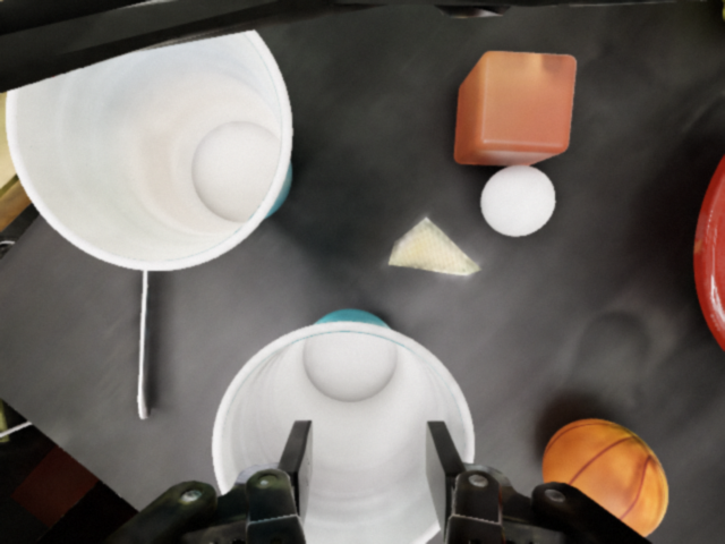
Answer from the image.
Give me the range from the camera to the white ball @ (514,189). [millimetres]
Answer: 223
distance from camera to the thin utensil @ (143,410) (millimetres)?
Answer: 255
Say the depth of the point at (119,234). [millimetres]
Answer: 162
